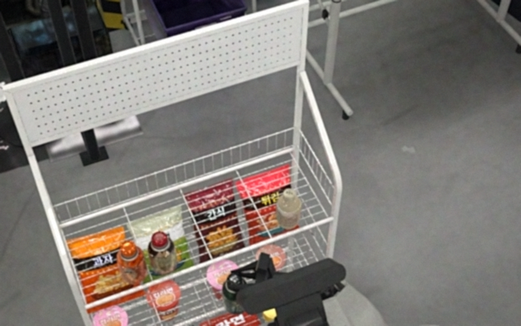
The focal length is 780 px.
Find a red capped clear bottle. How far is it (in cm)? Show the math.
Position in the image: (159, 264)
Edge pixels: (149, 259), (176, 253)
Size in the image = √((176 − 149)² + (259 − 253)²) = 28 px
True size ≈ 6.7 cm
Depth = focal length × true size / size in the image = 780 × 6.7 / 28 = 186.6 cm
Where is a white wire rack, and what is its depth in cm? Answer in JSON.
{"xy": [32, 136], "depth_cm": 174.4}
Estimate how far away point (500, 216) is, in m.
3.088
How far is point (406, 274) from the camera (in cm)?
293.1
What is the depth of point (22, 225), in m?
3.049
